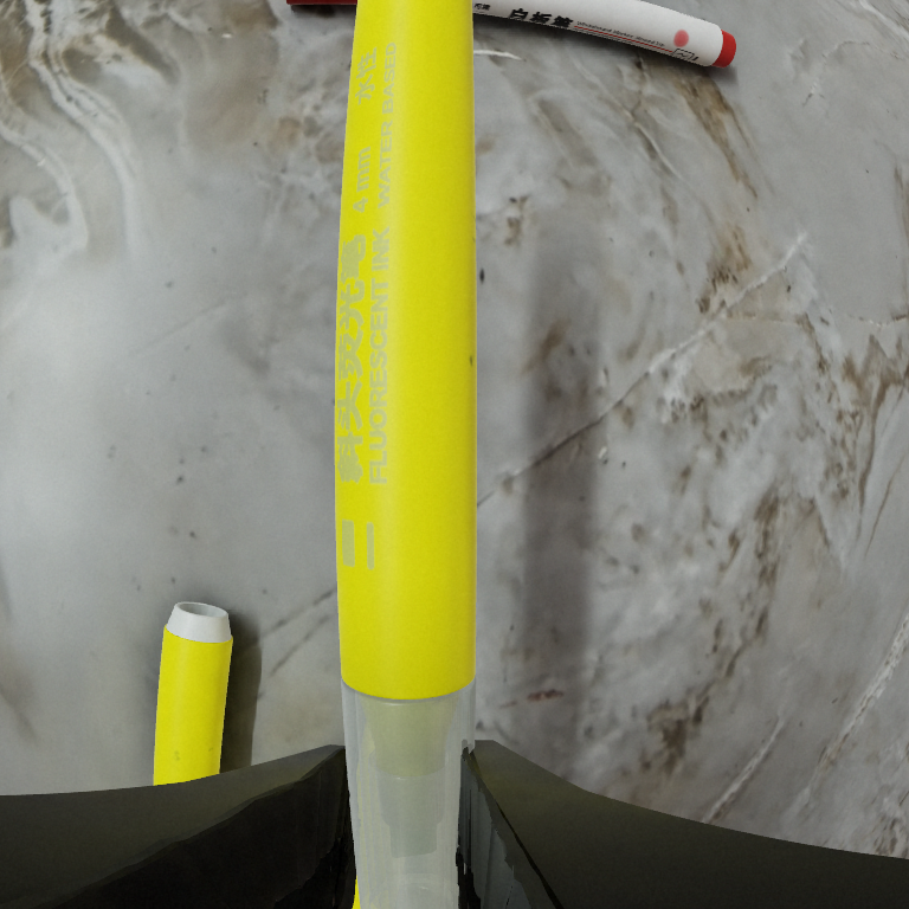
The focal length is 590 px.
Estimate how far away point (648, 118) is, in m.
0.154
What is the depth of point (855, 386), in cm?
16.5
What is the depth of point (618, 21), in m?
0.141
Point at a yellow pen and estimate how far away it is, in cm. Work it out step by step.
Position in the image: (378, 354)
Edge pixels: (336, 349), (476, 349)
Apparent span = 476 − 336 = 140 px
Real span ≈ 1.4 cm
Distance from the camera = focal length × real span ÷ apparent span = 590 × 1.4 ÷ 140 = 5.9 cm
